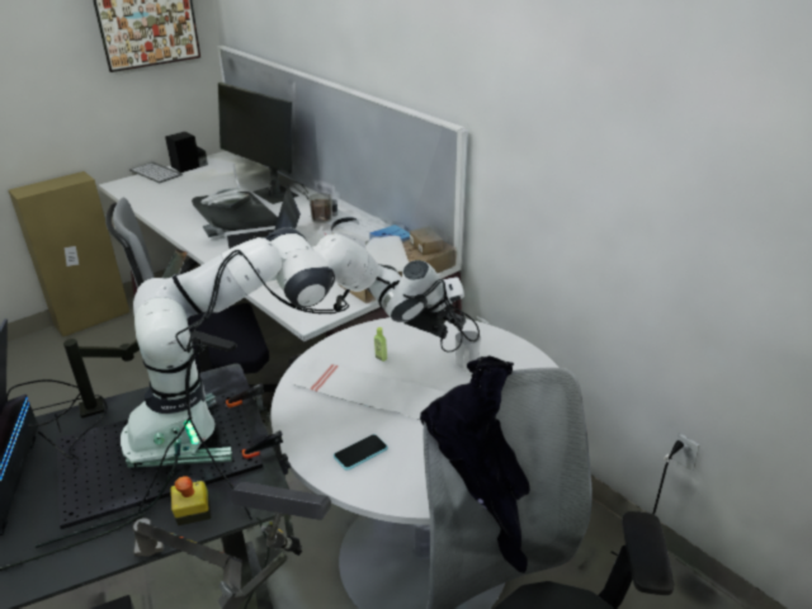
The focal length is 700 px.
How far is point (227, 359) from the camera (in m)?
2.720
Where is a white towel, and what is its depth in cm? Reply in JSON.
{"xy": [397, 392], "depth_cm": 210.7}
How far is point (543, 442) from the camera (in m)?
1.724
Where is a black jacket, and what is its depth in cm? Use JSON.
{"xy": [497, 490], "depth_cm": 166.7}
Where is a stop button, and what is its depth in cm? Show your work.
Pixel: (185, 495)
Endpoints: (190, 478), (190, 522)
Size in pixels = 522 - 478 = 44 px
Actual size ≈ 9.9 cm
Distance = focal length · actual size / size in pixels = 700 · 9.9 / 44 = 157.5 cm
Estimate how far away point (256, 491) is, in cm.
119.7
